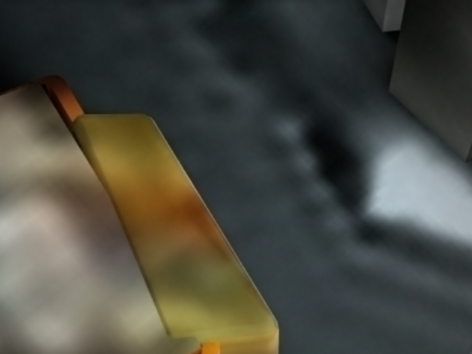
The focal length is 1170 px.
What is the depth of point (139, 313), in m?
0.337
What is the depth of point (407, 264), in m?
0.409
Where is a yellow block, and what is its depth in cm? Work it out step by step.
Pixel: (132, 174)
Endpoints: (141, 273), (218, 226)
Size in the image = √((218 - 141)² + (273 - 226)²) = 90 px
True size ≈ 2.7 cm
Depth = focal length × true size / size in the image = 1170 × 2.7 / 90 = 35.1 cm
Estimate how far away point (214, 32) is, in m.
0.442
